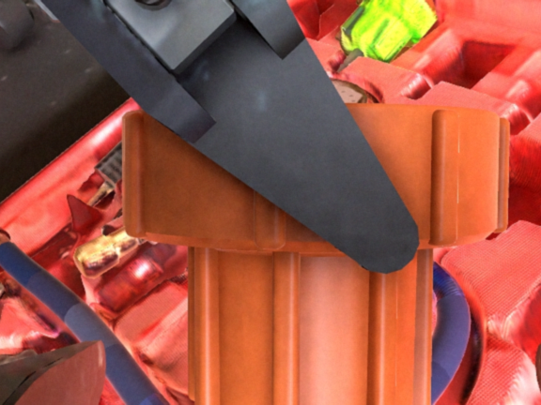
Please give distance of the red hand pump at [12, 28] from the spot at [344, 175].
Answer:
28 in
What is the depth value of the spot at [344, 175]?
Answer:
4 in
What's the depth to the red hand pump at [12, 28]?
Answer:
29 in
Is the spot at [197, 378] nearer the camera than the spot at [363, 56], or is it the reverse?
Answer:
the spot at [197, 378]
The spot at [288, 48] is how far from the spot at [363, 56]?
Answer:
16 in
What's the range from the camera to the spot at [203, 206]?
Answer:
4 in
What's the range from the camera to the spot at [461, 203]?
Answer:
4 in
